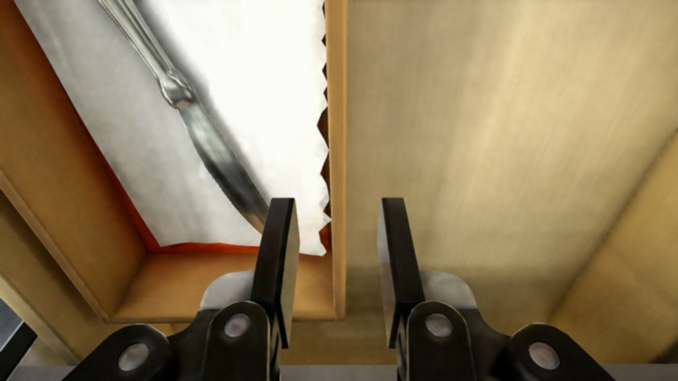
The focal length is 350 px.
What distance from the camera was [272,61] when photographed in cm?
16.6

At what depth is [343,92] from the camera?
4.95 inches

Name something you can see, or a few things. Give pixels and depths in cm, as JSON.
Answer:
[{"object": "knife", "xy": [179, 94], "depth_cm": 16.9}]

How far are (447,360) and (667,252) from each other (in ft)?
0.750

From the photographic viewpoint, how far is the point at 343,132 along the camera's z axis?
13.6cm

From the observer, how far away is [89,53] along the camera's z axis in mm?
161

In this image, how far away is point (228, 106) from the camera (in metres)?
0.182

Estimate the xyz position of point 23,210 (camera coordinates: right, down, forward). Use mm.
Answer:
(-144, 9, 159)

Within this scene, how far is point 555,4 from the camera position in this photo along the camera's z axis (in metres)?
0.163

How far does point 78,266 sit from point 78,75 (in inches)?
3.92

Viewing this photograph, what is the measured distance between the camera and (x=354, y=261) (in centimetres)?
27.4

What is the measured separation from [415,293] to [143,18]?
164mm

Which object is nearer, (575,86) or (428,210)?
(575,86)

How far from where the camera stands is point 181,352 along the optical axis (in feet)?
0.234

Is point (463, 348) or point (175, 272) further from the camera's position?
point (175, 272)

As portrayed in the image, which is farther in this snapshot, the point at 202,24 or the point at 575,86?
the point at 575,86

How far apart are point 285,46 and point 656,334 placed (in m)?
0.276

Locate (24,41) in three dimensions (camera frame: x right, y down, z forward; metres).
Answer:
(-0.141, -0.067, 0.156)
